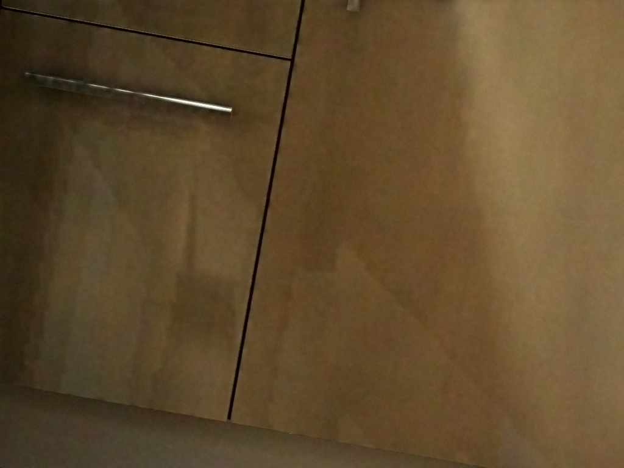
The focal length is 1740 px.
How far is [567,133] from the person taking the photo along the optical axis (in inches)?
65.58

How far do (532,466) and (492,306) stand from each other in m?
0.161

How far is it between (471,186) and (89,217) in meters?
0.367

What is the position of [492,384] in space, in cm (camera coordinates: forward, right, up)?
(167.8, 17.4, -14.6)

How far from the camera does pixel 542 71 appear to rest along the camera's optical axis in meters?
1.662

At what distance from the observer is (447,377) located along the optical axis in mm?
1678

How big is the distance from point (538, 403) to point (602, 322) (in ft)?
0.327

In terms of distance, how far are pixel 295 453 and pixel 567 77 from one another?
462mm

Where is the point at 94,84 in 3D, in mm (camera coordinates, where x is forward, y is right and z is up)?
(1619, -203, 139)

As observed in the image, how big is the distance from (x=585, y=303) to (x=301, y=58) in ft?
1.180

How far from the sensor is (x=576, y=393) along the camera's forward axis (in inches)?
66.13

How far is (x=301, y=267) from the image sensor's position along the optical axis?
1670 millimetres

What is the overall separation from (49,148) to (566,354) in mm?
534

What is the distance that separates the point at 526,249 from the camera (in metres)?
1.671

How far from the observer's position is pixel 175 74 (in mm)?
1659

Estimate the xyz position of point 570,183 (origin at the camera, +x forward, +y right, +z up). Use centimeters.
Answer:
(166.8, 24.8, 4.9)

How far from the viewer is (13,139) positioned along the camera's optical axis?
5.449ft

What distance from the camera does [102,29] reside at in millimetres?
1656
